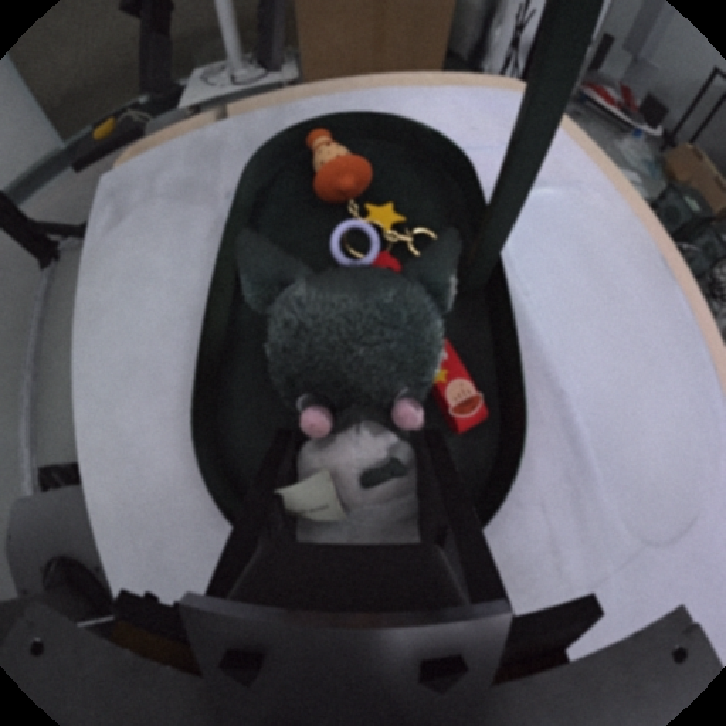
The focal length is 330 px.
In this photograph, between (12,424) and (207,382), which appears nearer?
(207,382)

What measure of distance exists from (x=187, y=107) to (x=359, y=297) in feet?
6.187

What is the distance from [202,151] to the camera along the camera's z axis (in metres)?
0.227

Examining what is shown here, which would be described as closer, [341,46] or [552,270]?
[552,270]

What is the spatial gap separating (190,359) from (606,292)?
0.923ft

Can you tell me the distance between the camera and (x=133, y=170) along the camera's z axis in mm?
225

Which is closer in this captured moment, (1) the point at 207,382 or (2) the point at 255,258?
(2) the point at 255,258

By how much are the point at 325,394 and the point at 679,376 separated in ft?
0.884

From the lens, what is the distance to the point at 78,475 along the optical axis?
23.41 inches

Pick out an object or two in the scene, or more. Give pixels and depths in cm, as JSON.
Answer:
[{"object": "cowboy keychain", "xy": [342, 183], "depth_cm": 17.7}]

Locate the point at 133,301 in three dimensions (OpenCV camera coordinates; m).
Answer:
(-0.156, -0.042, 0.181)

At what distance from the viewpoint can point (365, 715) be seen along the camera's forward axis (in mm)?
18

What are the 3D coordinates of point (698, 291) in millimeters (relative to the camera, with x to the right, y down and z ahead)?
(378, -81, 221)

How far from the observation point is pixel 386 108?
0.245m

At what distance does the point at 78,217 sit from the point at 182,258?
1615 mm

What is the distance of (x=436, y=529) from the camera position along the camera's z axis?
0.258ft

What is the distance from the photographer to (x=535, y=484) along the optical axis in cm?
15.1

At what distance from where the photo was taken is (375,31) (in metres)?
0.938
